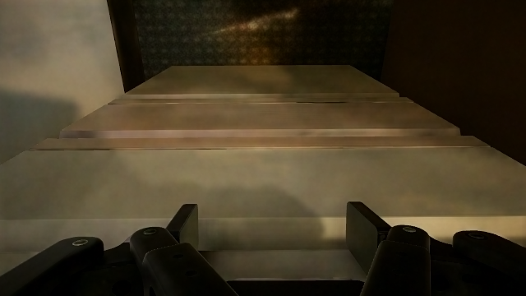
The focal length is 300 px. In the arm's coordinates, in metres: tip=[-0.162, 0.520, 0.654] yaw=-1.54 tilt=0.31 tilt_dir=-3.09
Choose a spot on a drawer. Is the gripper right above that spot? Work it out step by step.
Drawer: at (173, 134)
Spot straight below the gripper: (263, 55)
Offset right in the picture ≈ -0.090 m
Offset up in the picture ≈ -0.014 m
Picture right, in the arm's axes = (cos(yaw), sin(yaw)) = (cos(-1.54), sin(-1.54)) = (0.031, -1.000)
Picture up, in the arm's axes = (-sin(yaw), cos(yaw)) = (1.000, 0.031)
Move = offset right · picture right + offset up · picture up = -0.090 · (0.031, -1.000) + (-0.014) · (1.000, 0.031) = (-0.017, 0.090) m
Target = tip + move = (-0.162, 0.520) + (-0.017, 0.090) = (-0.179, 0.610) m
Length of the move = √((-0.017)² + 0.090²) = 0.092 m
Lined up (within 0.02 m)? 0.092 ≥ 0.02, so no
